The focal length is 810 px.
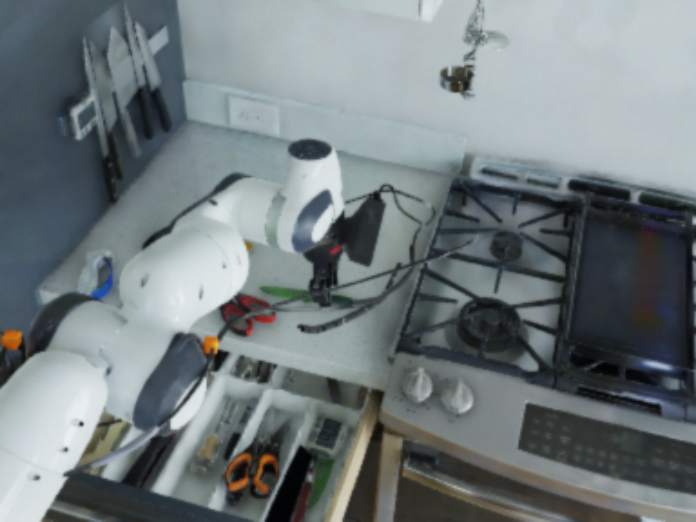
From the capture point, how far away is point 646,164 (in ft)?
5.572

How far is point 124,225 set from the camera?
65.89 inches

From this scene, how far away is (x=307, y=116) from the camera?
6.109 feet

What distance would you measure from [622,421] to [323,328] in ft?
1.727

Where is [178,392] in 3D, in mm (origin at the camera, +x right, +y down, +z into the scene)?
(-187, 146, 903)

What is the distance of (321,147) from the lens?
4.118 ft

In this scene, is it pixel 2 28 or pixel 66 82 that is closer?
pixel 2 28

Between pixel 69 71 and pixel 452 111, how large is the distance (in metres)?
0.783

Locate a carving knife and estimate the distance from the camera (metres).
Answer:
(144,96), 1.711 metres

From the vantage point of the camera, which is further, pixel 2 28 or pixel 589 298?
pixel 589 298

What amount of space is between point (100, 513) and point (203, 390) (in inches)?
18.28

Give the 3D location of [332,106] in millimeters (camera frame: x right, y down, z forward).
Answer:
(-35, -355, 1850)

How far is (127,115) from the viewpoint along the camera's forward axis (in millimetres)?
1664

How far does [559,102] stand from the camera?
5.480 feet

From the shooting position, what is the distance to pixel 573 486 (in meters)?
1.263

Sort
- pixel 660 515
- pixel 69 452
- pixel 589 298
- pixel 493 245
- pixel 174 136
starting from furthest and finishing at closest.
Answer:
pixel 174 136
pixel 493 245
pixel 589 298
pixel 660 515
pixel 69 452

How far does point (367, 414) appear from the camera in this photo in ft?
4.655

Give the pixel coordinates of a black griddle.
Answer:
[649, 298]

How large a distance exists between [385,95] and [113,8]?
58.8cm
